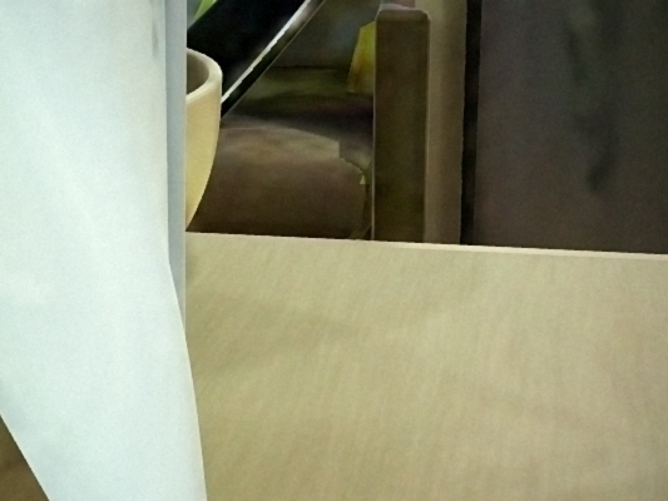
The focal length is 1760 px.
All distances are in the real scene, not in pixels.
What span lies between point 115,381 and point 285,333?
439 millimetres

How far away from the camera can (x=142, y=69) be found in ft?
1.77

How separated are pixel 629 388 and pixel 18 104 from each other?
453 millimetres

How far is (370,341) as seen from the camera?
0.92 metres

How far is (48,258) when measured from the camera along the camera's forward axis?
48.5 cm

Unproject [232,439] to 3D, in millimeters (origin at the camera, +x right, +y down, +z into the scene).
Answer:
(-46, 85, 795)

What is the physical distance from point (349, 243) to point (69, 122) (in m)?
0.60

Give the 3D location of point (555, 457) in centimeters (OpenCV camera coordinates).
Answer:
(9.8, 9.1, 77.8)

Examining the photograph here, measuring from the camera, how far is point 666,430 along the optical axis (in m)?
0.81

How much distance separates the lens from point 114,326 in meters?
0.49

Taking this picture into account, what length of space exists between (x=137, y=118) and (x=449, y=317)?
45.1 centimetres

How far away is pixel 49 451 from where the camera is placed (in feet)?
1.57

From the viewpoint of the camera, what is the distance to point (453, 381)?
0.86 meters

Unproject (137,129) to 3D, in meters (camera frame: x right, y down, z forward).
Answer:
(-0.058, -0.036, 0.524)

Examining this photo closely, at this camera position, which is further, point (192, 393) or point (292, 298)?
point (292, 298)

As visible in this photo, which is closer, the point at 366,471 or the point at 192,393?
the point at 192,393

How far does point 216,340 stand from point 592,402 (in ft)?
0.66

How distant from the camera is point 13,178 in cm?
48.2

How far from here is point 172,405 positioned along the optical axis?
19.71 inches

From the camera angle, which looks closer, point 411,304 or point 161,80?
point 161,80

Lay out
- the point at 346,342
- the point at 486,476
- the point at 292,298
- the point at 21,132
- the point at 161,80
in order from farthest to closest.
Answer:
the point at 292,298
the point at 346,342
the point at 486,476
the point at 161,80
the point at 21,132

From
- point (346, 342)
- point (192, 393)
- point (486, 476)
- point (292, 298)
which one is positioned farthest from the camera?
point (292, 298)

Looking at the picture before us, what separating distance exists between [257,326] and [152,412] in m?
0.44
